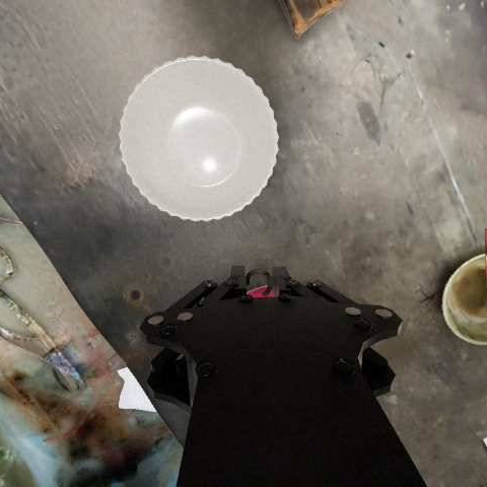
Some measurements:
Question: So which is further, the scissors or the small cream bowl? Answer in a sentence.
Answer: As for the scissors and the small cream bowl, the farther away is the scissors.

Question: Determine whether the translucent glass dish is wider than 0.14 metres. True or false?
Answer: False.

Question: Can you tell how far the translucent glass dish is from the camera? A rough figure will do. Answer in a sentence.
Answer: Measured from the camera, the translucent glass dish is 0.19 metres away.

